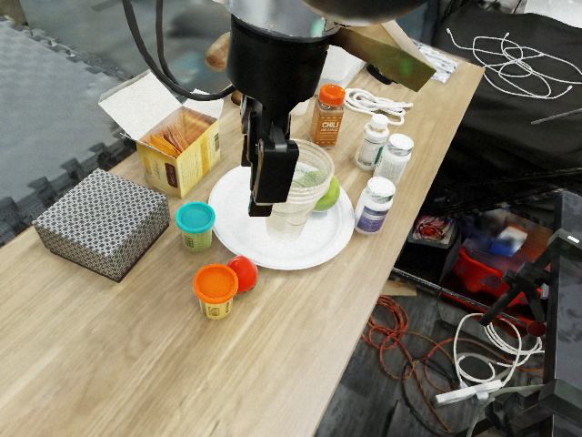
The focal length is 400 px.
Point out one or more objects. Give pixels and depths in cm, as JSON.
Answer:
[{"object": "yellow open carton box", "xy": [150, 112], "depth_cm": 59.5}, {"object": "white bottle", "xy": [386, 166], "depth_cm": 65.6}, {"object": "patterned box", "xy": [91, 223], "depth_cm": 48.7}]

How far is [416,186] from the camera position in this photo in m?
0.700

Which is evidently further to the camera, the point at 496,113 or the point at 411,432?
the point at 411,432

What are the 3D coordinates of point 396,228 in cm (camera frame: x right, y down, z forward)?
(16.6, 1.6, 62.7)

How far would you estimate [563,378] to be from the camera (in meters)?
0.445

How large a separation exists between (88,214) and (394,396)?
4.541ft

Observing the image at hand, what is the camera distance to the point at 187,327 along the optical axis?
480 millimetres

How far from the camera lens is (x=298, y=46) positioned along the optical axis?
0.271 meters

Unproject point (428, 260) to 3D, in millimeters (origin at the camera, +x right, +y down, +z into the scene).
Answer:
(643, 197, 1873)

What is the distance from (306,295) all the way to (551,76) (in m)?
1.521

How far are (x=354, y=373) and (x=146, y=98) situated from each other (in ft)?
4.327

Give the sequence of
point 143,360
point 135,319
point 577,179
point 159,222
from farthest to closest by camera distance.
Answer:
point 577,179
point 159,222
point 135,319
point 143,360

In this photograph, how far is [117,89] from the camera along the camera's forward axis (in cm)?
56.8

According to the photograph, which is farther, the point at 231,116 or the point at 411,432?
the point at 411,432

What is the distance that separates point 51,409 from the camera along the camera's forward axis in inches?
15.97

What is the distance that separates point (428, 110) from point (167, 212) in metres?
0.607

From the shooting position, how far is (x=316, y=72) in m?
0.303

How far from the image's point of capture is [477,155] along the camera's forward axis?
4.035 feet
